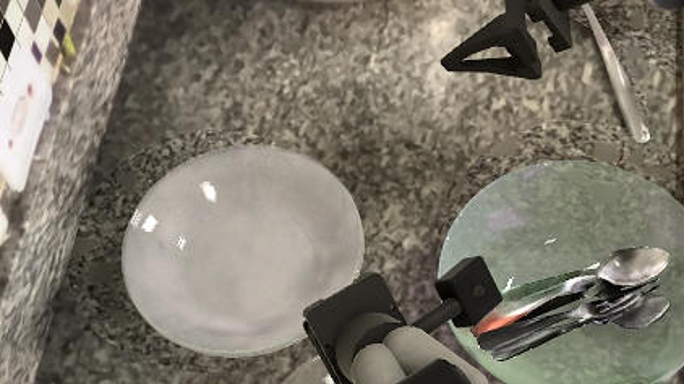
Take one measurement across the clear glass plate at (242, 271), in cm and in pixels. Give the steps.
True size ≈ 22.2 cm
Edges: (158, 330), (323, 165)
Size in pixels = sqrt((323 - 158)^2 + (330 - 165)^2) = 233 px
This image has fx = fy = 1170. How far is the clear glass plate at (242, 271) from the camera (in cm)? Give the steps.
Distance from the camera = focal length * true size / size in pixels = 1170 * 22.2 / 233 = 111.5 cm
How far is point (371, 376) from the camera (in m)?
0.799
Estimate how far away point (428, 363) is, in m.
0.792
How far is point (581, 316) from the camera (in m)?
1.047
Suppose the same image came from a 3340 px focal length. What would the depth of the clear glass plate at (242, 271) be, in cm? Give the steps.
Distance from the camera = focal length * true size / size in pixels = 3340 * 22.2 / 233 = 318.2 cm
